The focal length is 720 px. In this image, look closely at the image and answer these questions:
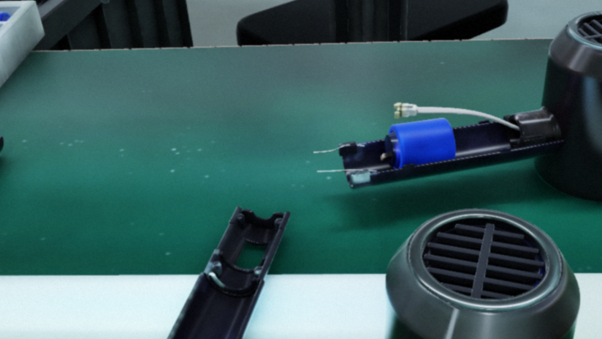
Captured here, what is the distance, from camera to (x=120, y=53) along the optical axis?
0.662 m

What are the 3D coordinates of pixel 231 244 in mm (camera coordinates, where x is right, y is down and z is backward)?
(-40, 43, -414)

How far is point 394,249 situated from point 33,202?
239 millimetres

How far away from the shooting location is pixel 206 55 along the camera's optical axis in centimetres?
64.7

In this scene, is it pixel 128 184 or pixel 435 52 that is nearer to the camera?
pixel 128 184

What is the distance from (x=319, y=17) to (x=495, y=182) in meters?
1.004

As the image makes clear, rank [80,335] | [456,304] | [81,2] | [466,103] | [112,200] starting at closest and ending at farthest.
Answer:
[456,304], [80,335], [112,200], [466,103], [81,2]

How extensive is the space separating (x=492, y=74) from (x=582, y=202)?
0.175m

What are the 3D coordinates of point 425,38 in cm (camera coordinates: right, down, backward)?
(22.9, -24.0, -131.8)

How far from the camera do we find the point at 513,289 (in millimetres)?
259

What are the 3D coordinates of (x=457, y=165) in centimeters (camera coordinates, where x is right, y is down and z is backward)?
(9.3, -0.3, -42.7)

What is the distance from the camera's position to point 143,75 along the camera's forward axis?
0.621 m

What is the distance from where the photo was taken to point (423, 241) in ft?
0.914

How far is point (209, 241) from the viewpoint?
1.430 feet

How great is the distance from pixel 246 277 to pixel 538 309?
18.9cm

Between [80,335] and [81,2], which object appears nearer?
[80,335]

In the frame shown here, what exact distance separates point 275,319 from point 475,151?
17.0cm

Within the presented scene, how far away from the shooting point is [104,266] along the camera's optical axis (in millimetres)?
423

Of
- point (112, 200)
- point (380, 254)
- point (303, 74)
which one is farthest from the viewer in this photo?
point (303, 74)

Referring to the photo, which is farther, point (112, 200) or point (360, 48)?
point (360, 48)

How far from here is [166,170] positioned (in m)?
0.500

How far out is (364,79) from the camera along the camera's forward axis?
23.31 inches

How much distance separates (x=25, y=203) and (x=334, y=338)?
0.236 meters
